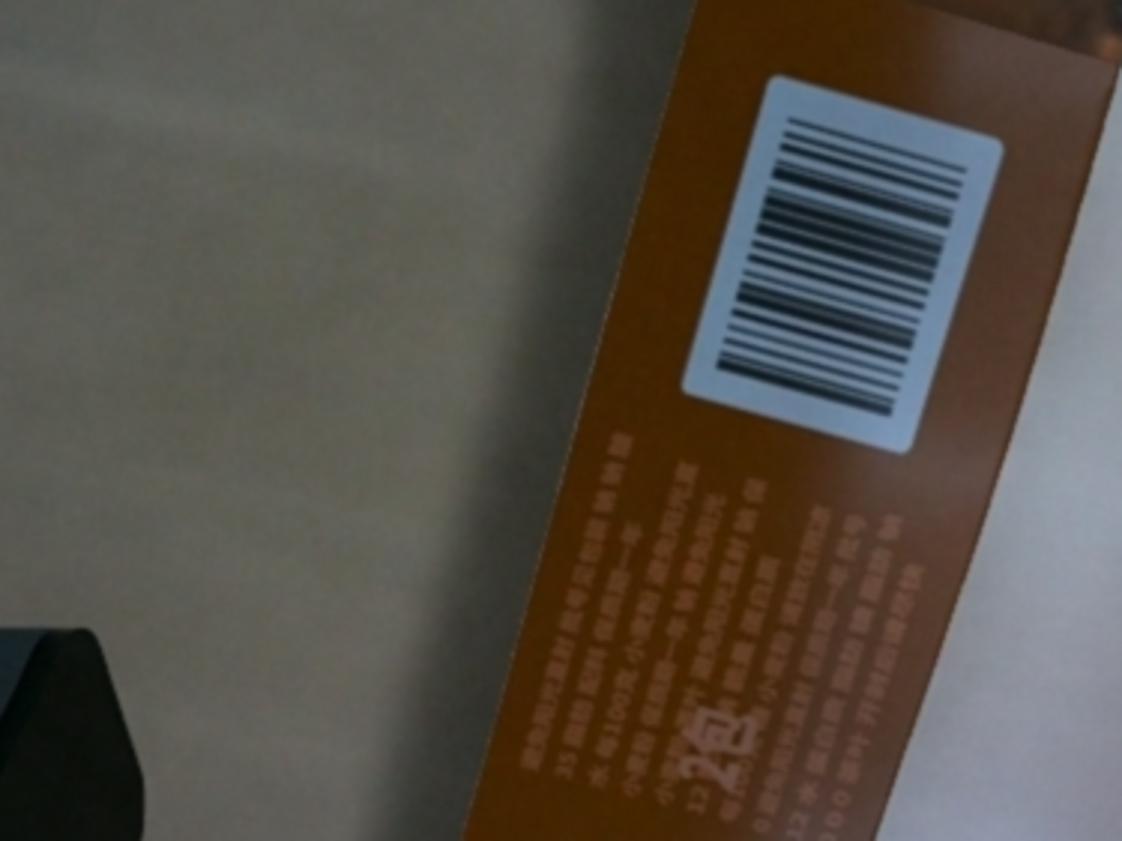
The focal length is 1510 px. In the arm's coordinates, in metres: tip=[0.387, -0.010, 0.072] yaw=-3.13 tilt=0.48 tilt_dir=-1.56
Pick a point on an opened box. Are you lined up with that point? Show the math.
Opened box: at (833, 330)
Going straight down, the gripper lands at: (685, 461)
Error right in the picture ≈ 0.017 m
Error up in the picture ≈ 0.015 m
Picture right, in the arm's axes = (cos(yaw), sin(yaw)) = (cos(-3.13), sin(-3.13)) = (-1.000, -0.012)
Picture up, in the arm's axes = (-sin(yaw), cos(yaw)) = (0.012, -1.000)
Move = error right × picture right + error up × picture up = 0.017 × (-1.000, -0.012) + 0.015 × (0.012, -1.000) = (-0.017, -0.015) m
New position = tip + move = (0.387, -0.010) + (-0.017, -0.015) = (0.370, -0.025) m
Length of the move = √((-0.017)² + (-0.015)²) = 0.023 m
Lined up (within 0.02 m)? 0.023 ≥ 0.02, so no
